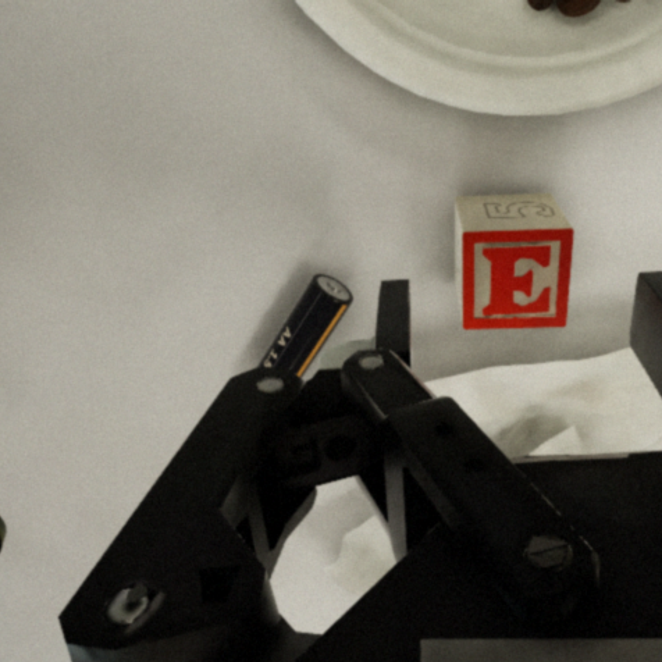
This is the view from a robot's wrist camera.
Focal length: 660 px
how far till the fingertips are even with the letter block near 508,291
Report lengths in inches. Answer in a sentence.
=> In the pointing direction, the distance still to close between the jaws and the letter block near 508,291 is 0.3 in.
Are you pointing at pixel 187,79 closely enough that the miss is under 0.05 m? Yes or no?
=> no
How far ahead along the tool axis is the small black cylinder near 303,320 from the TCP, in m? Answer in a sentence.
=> To be level with the small black cylinder near 303,320, the gripper must still advance 0.026 m.
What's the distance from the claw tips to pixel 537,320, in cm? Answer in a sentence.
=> Pixel 537,320 lies roughly 1.5 cm from the fingertips.
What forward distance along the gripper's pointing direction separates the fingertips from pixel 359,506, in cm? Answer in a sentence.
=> To be level with pixel 359,506, the gripper must still advance 3.9 cm.
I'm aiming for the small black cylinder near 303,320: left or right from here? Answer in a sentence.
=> To reach the small black cylinder near 303,320, the hand has to go left.
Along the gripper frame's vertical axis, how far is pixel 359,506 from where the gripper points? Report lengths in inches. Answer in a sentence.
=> The up/down move of the end effector in its own frame that lines it up with pixel 359,506 is 4.2 in down.
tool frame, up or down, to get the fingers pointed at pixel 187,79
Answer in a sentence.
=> To aim directly at pixel 187,79, the end effector must shift, in its own frame, up.
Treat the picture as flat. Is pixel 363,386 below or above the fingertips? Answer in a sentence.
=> In the picture, pixel 363,386 is below the fingertips.
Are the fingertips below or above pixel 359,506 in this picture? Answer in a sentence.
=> In the picture, the fingertips are above pixel 359,506.
